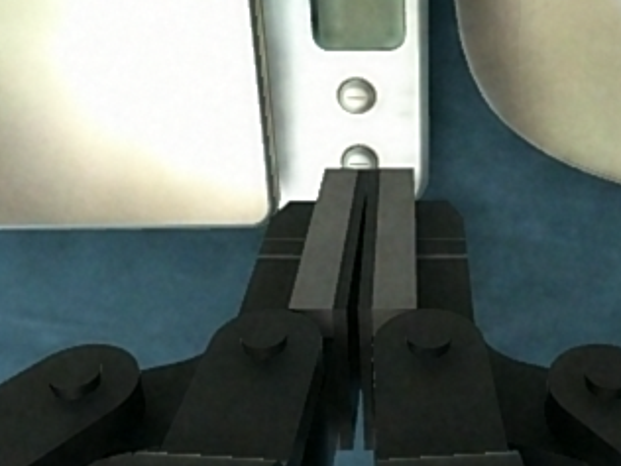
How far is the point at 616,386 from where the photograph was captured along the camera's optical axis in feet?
0.276

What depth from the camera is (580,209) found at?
16.0 centimetres

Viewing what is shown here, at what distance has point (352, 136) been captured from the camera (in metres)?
0.146

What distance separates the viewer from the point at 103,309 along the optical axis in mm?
185

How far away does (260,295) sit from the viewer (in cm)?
11.2

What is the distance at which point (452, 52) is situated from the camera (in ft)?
0.481

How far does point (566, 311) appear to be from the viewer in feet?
0.568

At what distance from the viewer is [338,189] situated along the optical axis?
12.5 cm

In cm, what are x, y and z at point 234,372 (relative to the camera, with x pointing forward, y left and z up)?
(9.3, 0.7, -1.4)

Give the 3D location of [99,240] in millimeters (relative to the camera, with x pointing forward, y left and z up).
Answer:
(176, 40, -1)

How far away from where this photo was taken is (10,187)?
0.150 metres
